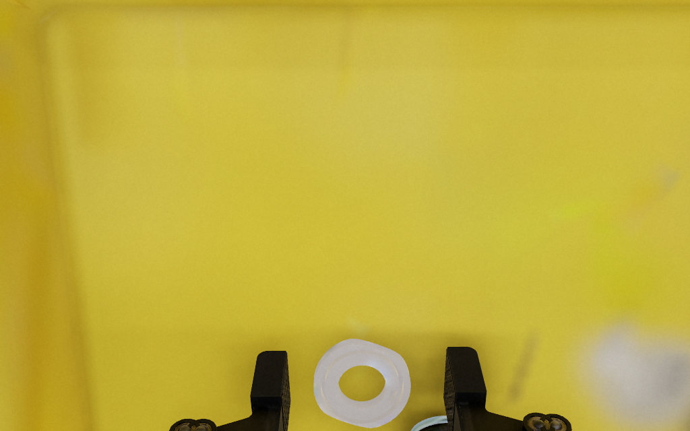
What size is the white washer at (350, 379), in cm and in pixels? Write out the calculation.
Actual span ≈ 2.7 cm
Edges: (316, 368), (408, 398)
Apparent span = √((408 - 316)² + (398 - 368)²) = 97 px
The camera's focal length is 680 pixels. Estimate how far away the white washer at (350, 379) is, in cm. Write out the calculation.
Distance from the camera = focal length × actual span / apparent span = 680 × 2.7 / 97 = 18.9 cm
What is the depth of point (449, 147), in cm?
17.5
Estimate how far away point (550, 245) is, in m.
0.183
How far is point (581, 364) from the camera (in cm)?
19.3
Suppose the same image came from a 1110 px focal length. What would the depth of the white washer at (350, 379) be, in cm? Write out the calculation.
Distance from the camera = focal length × actual span / apparent span = 1110 × 2.7 / 97 = 30.9 cm
